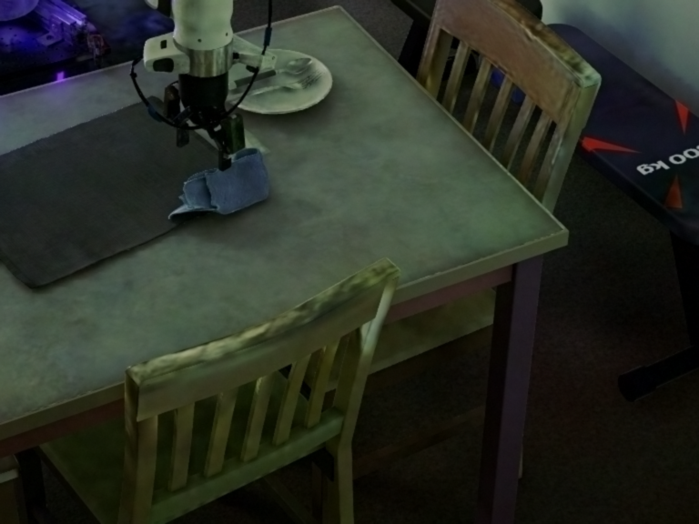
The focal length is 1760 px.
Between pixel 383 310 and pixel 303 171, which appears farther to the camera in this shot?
pixel 303 171

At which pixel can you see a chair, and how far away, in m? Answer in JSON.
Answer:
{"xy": [143, 462], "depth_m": 2.459}

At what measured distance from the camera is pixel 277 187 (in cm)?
282.9

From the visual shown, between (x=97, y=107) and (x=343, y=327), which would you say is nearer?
(x=343, y=327)

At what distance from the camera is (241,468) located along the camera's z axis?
2.640m

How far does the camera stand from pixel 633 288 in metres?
3.825

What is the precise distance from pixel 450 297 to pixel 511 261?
0.113 m

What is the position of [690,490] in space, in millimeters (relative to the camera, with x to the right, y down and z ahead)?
(653, 438, 3363)

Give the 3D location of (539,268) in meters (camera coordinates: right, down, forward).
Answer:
(0.304, 0.011, 2.813)

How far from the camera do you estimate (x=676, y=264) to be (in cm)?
357.4

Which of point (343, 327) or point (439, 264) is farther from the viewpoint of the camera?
point (439, 264)

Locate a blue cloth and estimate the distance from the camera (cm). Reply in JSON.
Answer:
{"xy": [230, 192], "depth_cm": 275.6}

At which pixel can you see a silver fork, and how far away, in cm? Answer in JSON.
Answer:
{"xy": [293, 86], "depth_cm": 303.1}

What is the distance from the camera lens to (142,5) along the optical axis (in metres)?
3.307

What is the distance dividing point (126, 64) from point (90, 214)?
437mm

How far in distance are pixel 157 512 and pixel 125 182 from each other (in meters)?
0.555

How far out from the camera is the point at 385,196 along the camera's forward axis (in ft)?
9.243

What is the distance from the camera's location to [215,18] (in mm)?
2528

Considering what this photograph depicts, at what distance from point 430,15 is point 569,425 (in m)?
0.987

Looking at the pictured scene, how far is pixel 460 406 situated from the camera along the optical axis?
353.2 centimetres
